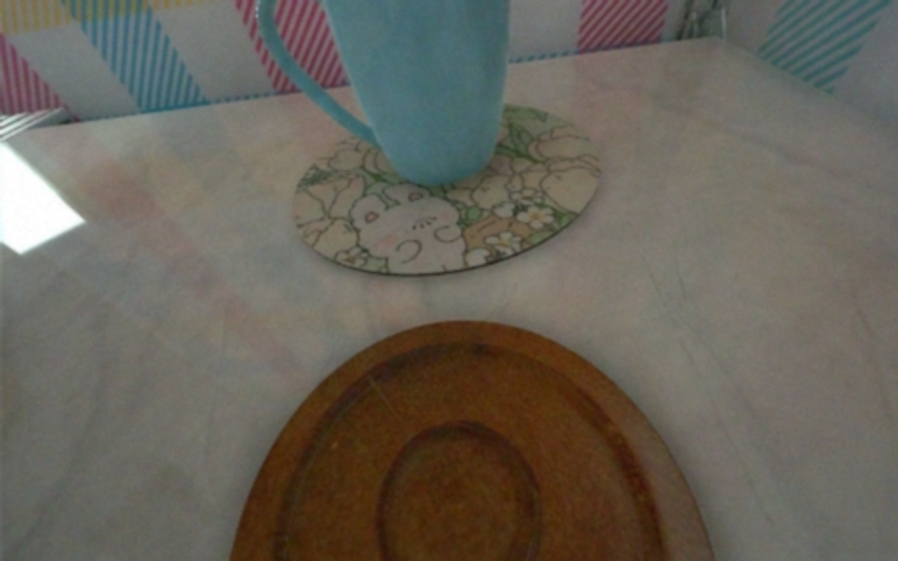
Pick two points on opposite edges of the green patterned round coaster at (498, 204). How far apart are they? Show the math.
True size ≈ 17.0 cm
Opposite edges: (294, 225), (601, 164)
Size in pixels = √((601 - 294)² + (225 - 164)²) = 313 px
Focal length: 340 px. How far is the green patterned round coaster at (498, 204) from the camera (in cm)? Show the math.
Depth = focal length · true size / size in pixels = 340 · 17.0 / 313 = 18.5 cm
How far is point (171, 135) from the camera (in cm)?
31.0
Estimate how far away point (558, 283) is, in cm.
14.0
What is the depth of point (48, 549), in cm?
9.8
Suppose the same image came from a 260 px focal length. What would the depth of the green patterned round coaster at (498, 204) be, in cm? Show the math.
Depth = focal length · true size / size in pixels = 260 · 17.0 / 313 = 14.1 cm
